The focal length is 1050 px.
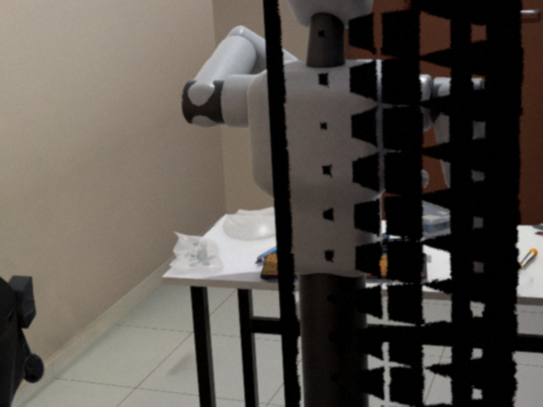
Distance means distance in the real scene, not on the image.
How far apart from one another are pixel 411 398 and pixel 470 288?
19.8 centimetres

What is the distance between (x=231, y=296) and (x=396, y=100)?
284.3cm

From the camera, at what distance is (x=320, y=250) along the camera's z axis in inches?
75.87

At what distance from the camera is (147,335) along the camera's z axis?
3858mm

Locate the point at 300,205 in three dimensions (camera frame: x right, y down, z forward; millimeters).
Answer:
(53, 4, 1909)

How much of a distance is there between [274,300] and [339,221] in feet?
7.36

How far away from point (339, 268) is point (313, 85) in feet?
1.13

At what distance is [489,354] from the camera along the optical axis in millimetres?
1462

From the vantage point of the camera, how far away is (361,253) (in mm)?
1484

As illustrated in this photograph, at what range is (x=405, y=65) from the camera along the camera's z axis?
1.38m

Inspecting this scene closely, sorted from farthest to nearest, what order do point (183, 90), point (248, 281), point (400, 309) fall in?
point (248, 281) → point (183, 90) → point (400, 309)

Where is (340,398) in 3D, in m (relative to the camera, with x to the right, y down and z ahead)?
(0.133, 0.376, 2.022)

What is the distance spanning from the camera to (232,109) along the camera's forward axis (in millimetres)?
1930

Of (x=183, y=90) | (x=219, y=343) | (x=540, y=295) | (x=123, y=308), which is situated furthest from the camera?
(x=123, y=308)

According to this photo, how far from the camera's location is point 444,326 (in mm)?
1473

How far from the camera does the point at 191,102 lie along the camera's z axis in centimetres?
195.9

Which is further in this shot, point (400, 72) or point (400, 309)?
point (400, 309)

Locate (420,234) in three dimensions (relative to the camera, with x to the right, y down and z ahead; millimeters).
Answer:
(205, 43, 1445)

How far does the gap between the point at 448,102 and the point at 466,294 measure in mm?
270

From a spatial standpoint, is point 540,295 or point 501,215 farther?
point 540,295

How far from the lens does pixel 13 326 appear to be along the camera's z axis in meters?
2.50

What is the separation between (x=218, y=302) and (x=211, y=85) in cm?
225.6

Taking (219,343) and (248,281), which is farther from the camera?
(219,343)
